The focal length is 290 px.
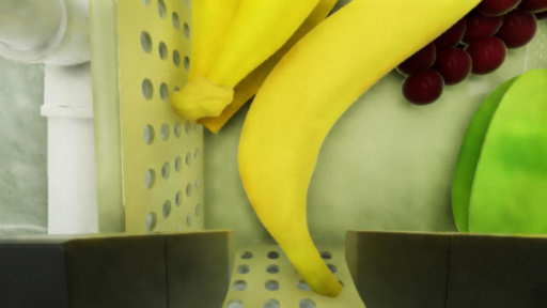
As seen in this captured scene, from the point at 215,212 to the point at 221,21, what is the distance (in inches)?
3.91

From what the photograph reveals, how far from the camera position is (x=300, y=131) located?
0.404ft

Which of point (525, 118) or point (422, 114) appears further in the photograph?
point (422, 114)

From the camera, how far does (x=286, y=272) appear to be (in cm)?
13.7

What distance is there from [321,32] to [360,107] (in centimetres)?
5.1

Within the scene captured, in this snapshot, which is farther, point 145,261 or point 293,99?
point 293,99

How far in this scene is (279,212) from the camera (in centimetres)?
12.4

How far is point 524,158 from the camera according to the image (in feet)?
0.429

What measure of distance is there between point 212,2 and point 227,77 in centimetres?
2.6

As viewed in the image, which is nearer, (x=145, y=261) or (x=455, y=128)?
(x=145, y=261)

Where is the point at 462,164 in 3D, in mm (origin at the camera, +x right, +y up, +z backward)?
(101, -5, -159)

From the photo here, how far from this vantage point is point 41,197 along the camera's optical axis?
16.1 centimetres

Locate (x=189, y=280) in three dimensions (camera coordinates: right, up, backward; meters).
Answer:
(-0.017, -0.025, -0.059)

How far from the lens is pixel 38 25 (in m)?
0.095

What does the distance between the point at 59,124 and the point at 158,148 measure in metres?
0.063

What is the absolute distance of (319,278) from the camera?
0.400 feet

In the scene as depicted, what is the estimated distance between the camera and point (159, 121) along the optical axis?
10.2 cm

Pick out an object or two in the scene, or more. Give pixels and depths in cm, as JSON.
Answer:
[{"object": "yellow banana", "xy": [267, 137], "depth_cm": 12.4}]
